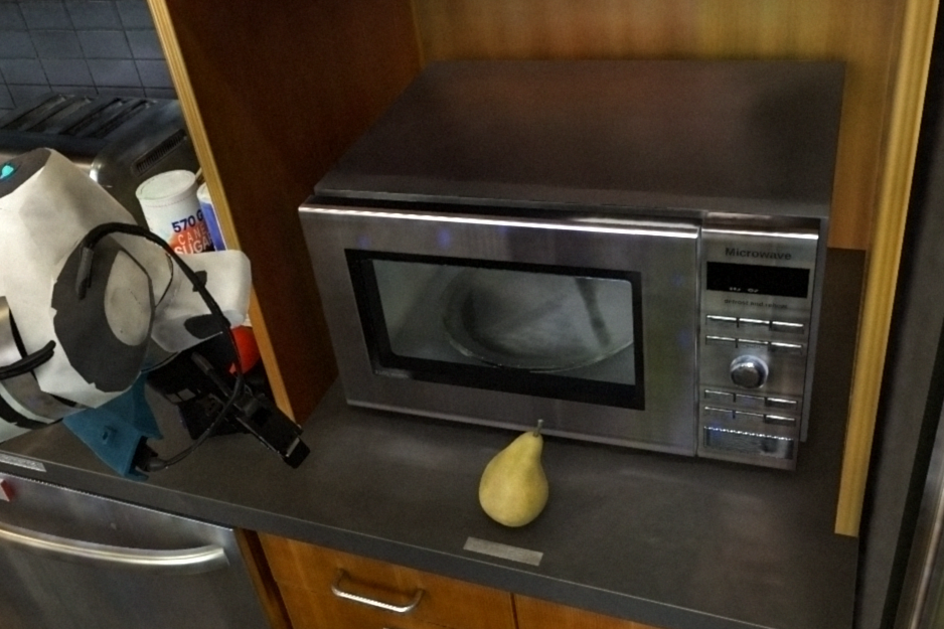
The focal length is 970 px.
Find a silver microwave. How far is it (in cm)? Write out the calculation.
Location: (677, 217)
Edges: (298, 210), (825, 266)
Size in pixels = sqrt((825 - 298)**2 + (266 - 210)**2) = 530 px
Actual size ~ 48.2 cm
Distance from the camera = focal length * actual size / size in pixels = 970 * 48.2 / 530 = 88.2 cm
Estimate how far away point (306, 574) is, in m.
1.099
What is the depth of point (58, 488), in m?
1.158
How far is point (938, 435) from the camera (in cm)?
49.1
